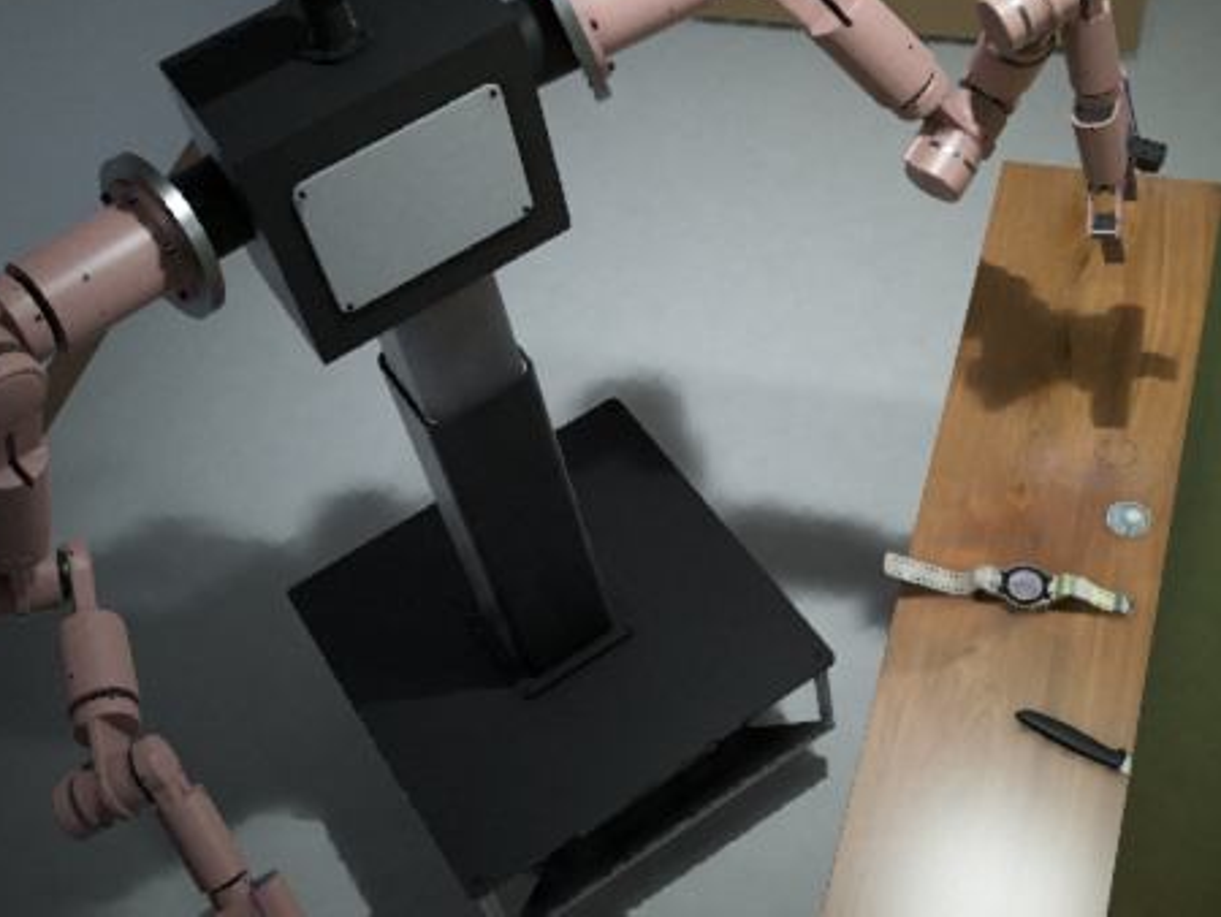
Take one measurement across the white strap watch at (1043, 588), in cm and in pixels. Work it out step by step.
Physical size ≈ 24.4 cm
Edge pixels: (892, 576), (1128, 595)
Size in pixels = sqrt((1128 - 892)^2 + (595 - 576)^2) = 237 px
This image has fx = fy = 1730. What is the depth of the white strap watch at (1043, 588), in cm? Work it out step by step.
Depth = focal length * physical size / size in pixels = 1730 * 24.4 / 237 = 178.1 cm
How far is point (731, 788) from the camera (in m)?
2.381
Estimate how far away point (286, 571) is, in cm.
289.3
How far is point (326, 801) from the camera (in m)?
2.617
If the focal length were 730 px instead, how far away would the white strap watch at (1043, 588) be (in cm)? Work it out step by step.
Depth = focal length * physical size / size in pixels = 730 * 24.4 / 237 = 75.2 cm
